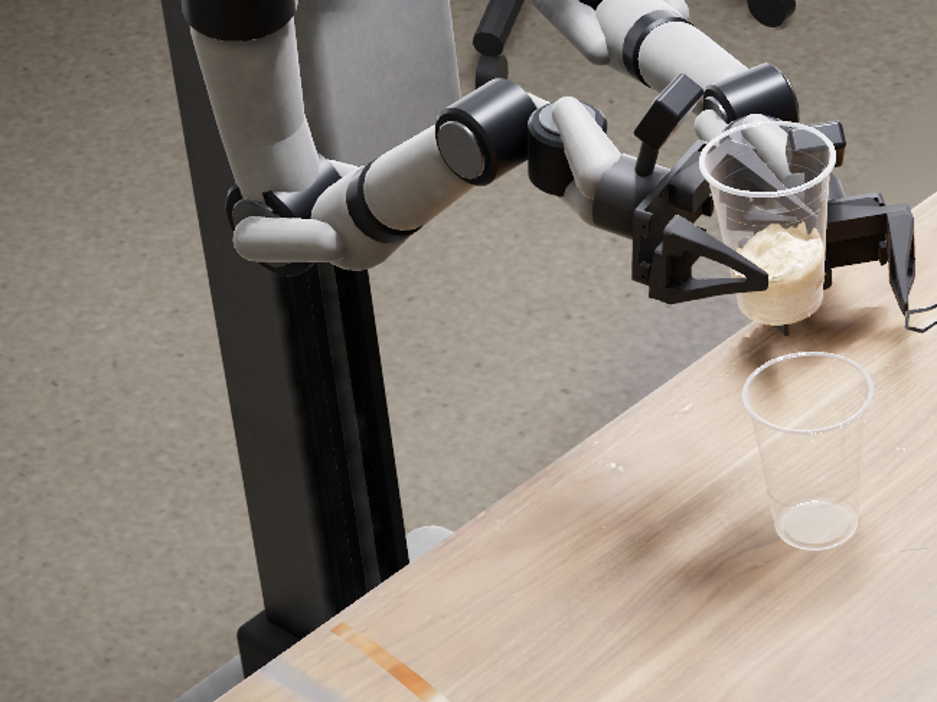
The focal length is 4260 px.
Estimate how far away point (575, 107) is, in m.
3.09
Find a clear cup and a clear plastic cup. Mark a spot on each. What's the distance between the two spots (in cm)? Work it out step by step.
Clear cup: at (793, 208), depth ≈ 296.4 cm
Clear plastic cup: at (792, 417), depth ≈ 311.4 cm
Difference in the image plane ≈ 14.6 cm
Depth difference = 311.4 - 296.4 = 15.0 cm
Total distance = sqrt(difference in the image plane^2 + depth difference^2) = sqrt(14.6^2 + 15.0^2) = 20.9 cm
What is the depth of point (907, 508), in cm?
313.7
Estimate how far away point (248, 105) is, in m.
3.27
